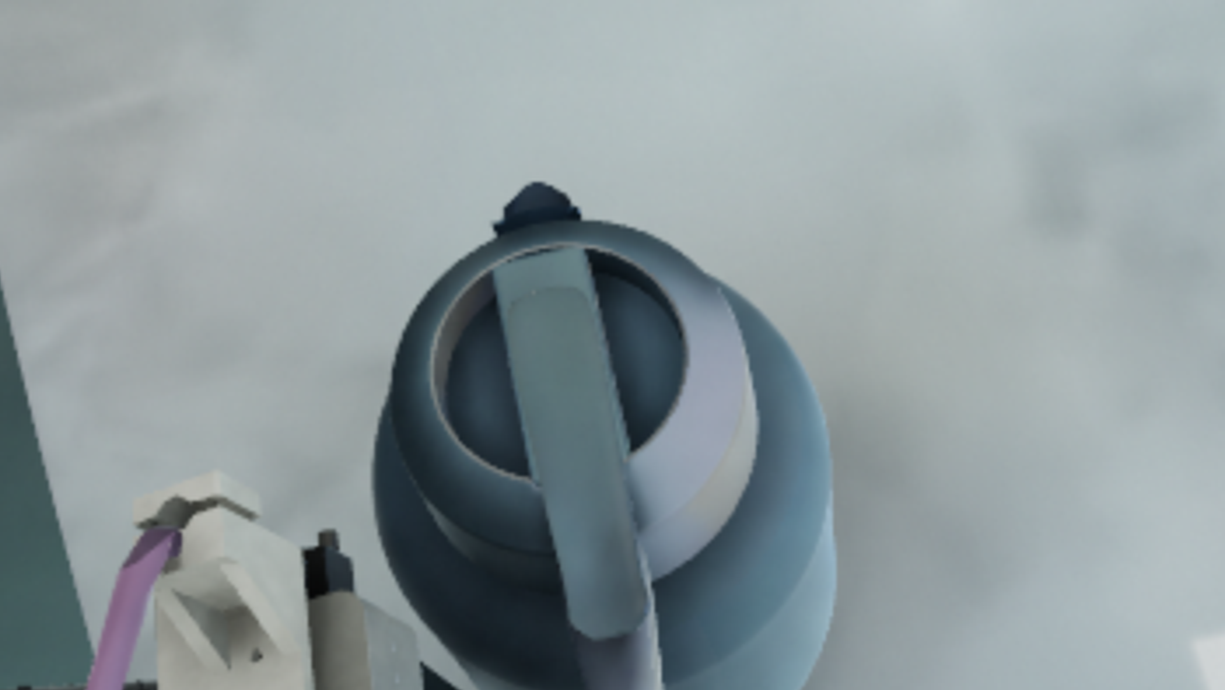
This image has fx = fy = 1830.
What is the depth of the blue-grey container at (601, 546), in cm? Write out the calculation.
Physical size ≈ 13.1 cm
Edge pixels: (463, 668), (804, 369)
Size in pixels = √((804 − 463)² + (668 − 369)²) = 454 px
Distance = focal length × physical size / size in pixels = 1830 × 13.1 / 454 = 52.8 cm
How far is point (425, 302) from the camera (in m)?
0.50
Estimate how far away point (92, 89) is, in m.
0.81
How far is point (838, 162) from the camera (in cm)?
74.3
